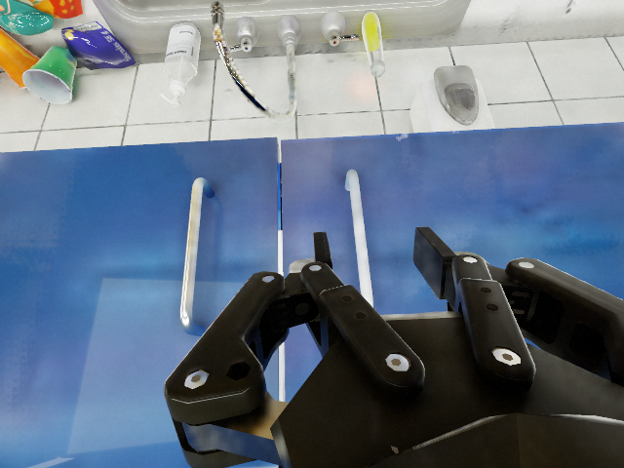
Q1. the depth at the surface at (575, 208)? [cm] Say it as you would aloud.
A1. Twenty-three centimetres

Q2. How far away from the viewer does the faucet spout near (224, 53) sit? [cm] Say it as you would aloud.
A2. Forty-nine centimetres

Q3. Length of the straight line joining the faucet spout near (224, 53) and the clear pump bottle near (175, 69)? [cm] Say it as you would aloud.
A3. Twenty-six centimetres

Q4. From this vantage point, how far off is the blue chip bag near (80, 45)? [cm] Say it as you would aloud.
A4. Seventy-one centimetres

